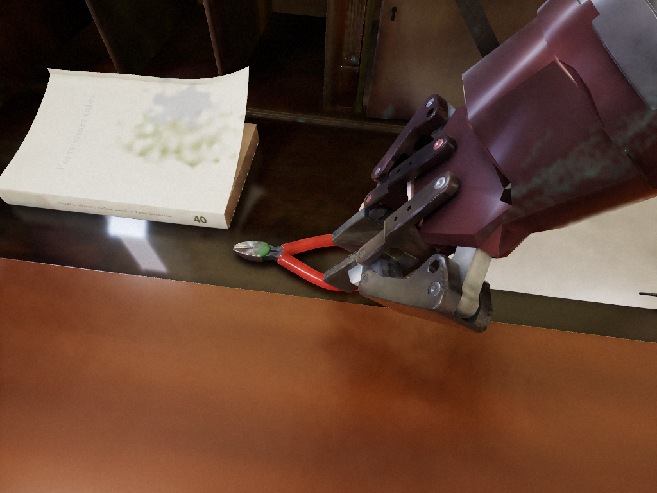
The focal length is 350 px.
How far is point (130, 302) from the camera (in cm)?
25.7
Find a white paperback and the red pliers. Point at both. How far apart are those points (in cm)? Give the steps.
White paperback: at (128, 168), depth ≈ 30.5 cm
Red pliers: at (257, 252), depth ≈ 27.9 cm
Gap across the image ≈ 13.9 cm
Depth gap = 30.5 - 27.9 = 2.6 cm
Straight-line distance = sqrt(gap across the image^2 + depth gap^2) = sqrt(13.9^2 + 2.6^2) = 14.1 cm
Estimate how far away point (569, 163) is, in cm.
10.5
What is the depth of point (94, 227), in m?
0.298
